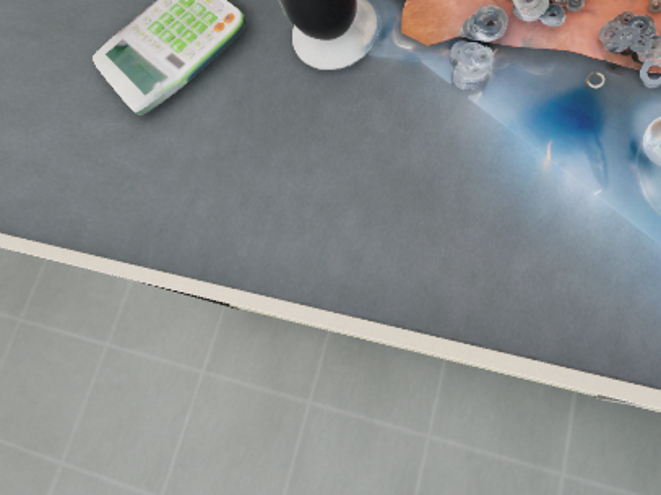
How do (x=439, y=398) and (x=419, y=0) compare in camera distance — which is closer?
(x=419, y=0)

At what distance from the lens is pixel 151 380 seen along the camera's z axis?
1.825 metres

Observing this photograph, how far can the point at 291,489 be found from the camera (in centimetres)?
160.3

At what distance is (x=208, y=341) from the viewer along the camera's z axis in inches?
70.69

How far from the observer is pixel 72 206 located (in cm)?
70.7

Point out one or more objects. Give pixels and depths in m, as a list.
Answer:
- orange cloth (439, 12): 0.612 m
- black mate cup (336, 12): 0.568 m

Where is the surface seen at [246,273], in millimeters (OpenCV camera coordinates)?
(-87, 26, 610)

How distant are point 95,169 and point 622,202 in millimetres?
615

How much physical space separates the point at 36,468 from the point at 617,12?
202.0 centimetres

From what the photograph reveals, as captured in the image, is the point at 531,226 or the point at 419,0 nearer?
the point at 531,226

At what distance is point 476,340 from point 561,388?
42.23 inches

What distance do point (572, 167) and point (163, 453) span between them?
1.586 meters

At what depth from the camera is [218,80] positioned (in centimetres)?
68.9

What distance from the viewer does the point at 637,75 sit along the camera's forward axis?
520 millimetres

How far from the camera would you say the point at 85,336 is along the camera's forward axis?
1943 mm

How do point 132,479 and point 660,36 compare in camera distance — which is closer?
point 660,36

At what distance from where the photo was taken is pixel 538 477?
1397mm

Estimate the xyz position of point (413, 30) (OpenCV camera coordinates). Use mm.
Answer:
(100, -260, 617)
